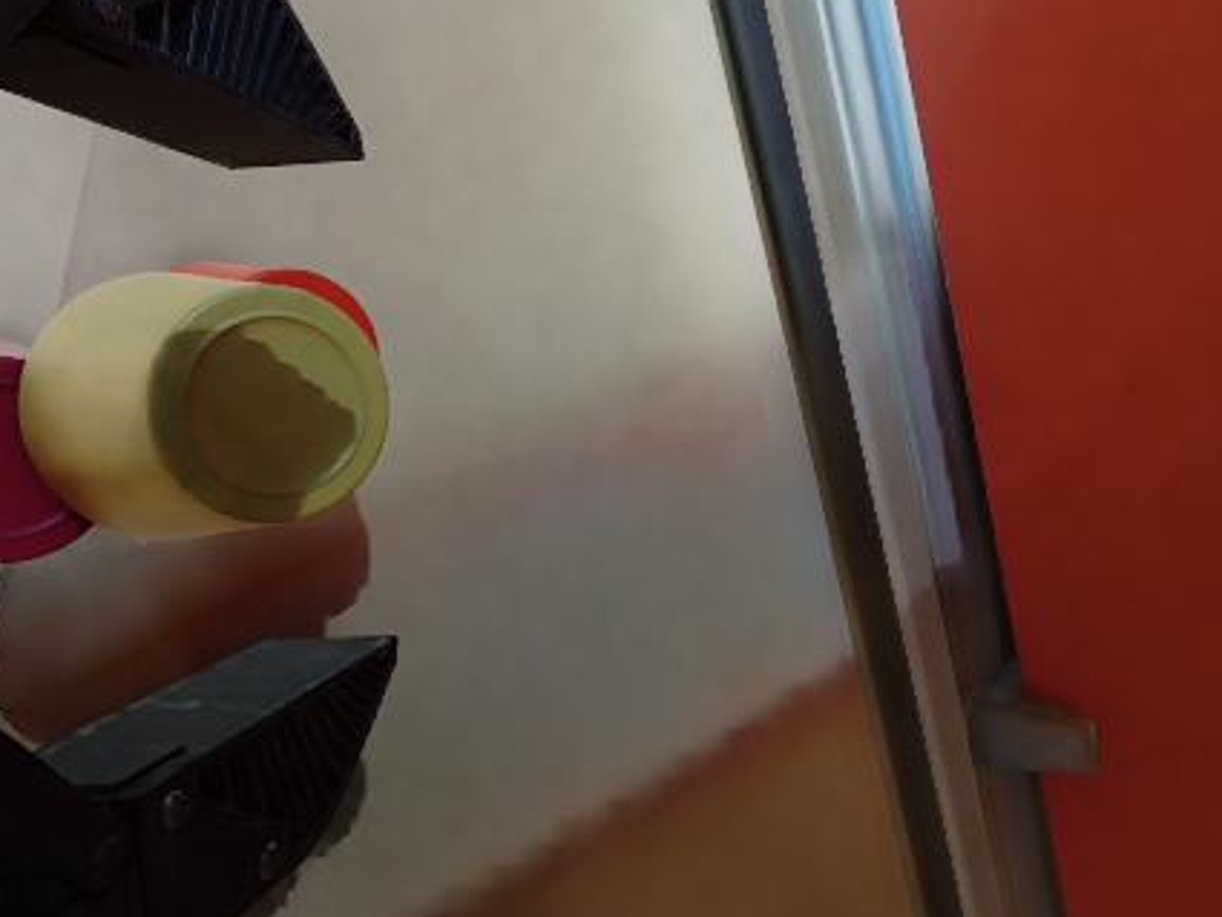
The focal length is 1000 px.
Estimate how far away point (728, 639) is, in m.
0.544
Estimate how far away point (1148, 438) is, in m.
0.491
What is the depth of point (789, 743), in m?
0.579
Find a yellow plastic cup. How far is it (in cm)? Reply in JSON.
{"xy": [171, 449], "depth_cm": 20.7}
